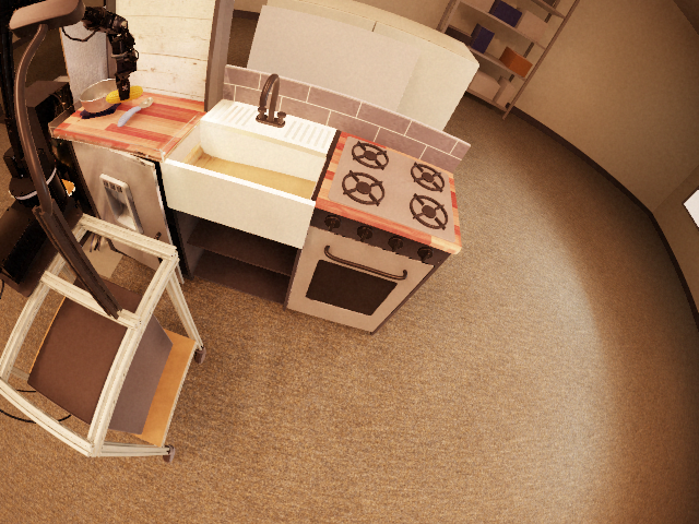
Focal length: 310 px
Q: Tell me how far into the scene the oven located at x=328, y=278 sits, measured from the camera. (in centimeters)
A: 80.2 cm
Q: Camera distance of the point at x=190, y=468? (in centimeters)
A: 63.8 cm
Q: depth of the point at x=272, y=344
(in centimeters)
A: 91.9 cm
Q: Camera-wise, the point at x=489, y=247 or the point at x=305, y=294, which is closer?
A: the point at x=305, y=294
Q: Depth difference? the point at x=509, y=212 vs. the point at x=378, y=163. (in centimeters)
A: 107.4 cm
Q: Q: distance between the oven located at x=328, y=278 and the point at x=509, y=212? (in centimeters)
A: 146.4 cm
Q: I want to know how far the point at x=489, y=247 is from the point at x=272, y=344. (in centimeters)
A: 116.7 cm
